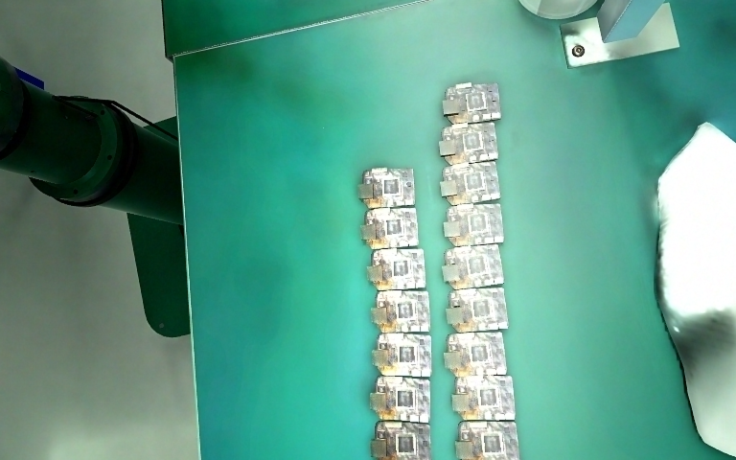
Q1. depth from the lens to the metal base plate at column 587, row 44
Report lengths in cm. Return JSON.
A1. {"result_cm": 43.7}

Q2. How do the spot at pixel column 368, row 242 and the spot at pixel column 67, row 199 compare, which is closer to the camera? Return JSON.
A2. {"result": "spot at pixel column 368, row 242"}

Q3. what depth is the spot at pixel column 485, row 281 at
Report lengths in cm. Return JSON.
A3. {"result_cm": 42.3}

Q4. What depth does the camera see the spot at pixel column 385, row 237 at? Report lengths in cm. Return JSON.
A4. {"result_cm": 44.6}

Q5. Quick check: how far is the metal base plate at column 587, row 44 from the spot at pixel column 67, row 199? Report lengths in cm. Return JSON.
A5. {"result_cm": 62.6}

